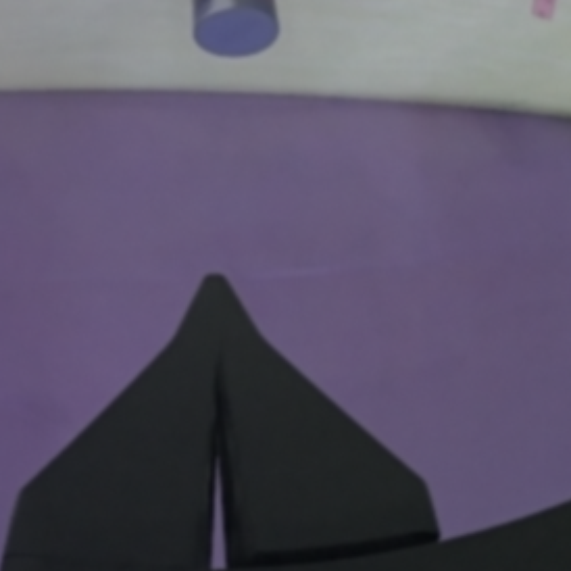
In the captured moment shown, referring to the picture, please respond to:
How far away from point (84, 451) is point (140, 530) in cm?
1.4

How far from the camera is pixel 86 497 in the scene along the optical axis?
0.148ft

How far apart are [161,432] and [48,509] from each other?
0.017 metres

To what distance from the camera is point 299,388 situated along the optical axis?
6.8 centimetres

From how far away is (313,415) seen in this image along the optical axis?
6.2 centimetres

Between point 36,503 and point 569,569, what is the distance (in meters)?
0.054

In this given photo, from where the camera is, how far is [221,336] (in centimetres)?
8.2

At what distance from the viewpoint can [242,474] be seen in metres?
0.051

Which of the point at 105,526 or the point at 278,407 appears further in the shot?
the point at 278,407

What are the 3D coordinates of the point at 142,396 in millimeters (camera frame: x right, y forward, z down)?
(-18, 64, 15)

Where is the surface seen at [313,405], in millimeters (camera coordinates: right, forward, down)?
(4, 64, 16)

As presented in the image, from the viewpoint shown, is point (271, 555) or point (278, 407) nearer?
point (271, 555)

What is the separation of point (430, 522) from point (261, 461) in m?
0.019

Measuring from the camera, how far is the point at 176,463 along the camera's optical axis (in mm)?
52

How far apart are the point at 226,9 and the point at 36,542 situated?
0.264m

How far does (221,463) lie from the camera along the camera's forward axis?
97 millimetres

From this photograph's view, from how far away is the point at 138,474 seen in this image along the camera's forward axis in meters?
0.050

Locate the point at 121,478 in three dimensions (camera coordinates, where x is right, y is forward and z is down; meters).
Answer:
(-0.016, 0.049, 0.021)

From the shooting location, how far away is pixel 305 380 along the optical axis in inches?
2.77
